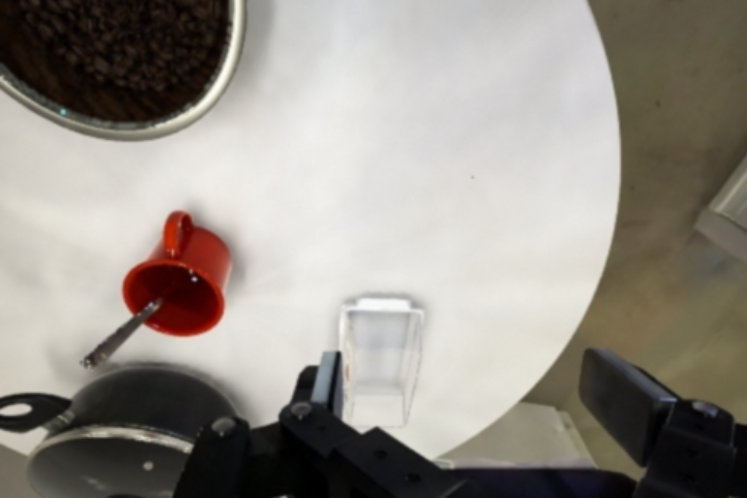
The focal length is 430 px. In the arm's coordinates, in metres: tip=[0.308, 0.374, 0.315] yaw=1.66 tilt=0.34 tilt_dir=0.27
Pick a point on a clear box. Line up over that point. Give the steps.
Clear box: pixel (378, 384)
Spot straight below the gripper: (381, 134)
Offset right in the picture ≈ -0.009 m
Offset up in the picture ≈ -0.258 m
Picture right, in the arm's axes = (cos(yaw), sin(yaw)) = (cos(1.66), sin(1.66)) = (-0.089, 0.996)
Picture up, in the arm's axes = (-sin(yaw), cos(yaw)) = (-0.996, -0.089)
Move = offset right × picture right + offset up × picture up = -0.009 × (-0.089, 0.996) + (-0.258) × (-0.996, -0.089) = (0.258, 0.014) m
New position = tip + move = (0.308, 0.374) + (0.258, 0.014) = (0.566, 0.388) m
Length of the move = √(0.258² + 0.014²) = 0.258 m
Lined up already (within 0.02 m)? 0.258 ≥ 0.02, so no
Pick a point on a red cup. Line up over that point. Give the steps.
Red cup: pixel (174, 249)
Spot straight below the gripper: (381, 134)
Offset right in the picture ≈ -0.196 m
Offset up in the picture ≈ -0.076 m
Picture right, in the arm's axes = (cos(yaw), sin(yaw)) = (cos(1.66), sin(1.66)) = (-0.089, 0.996)
Picture up, in the arm's axes = (-sin(yaw), cos(yaw)) = (-0.996, -0.089)
Move = offset right × picture right + offset up × picture up = -0.196 × (-0.089, 0.996) + (-0.076) × (-0.996, -0.089) = (0.093, -0.188) m
New position = tip + move = (0.308, 0.374) + (0.093, -0.188) = (0.401, 0.186) m
Length of the move = √(0.093² + (-0.188)²) = 0.210 m
Lined up already (within 0.02 m)? 0.210 ≥ 0.02, so no
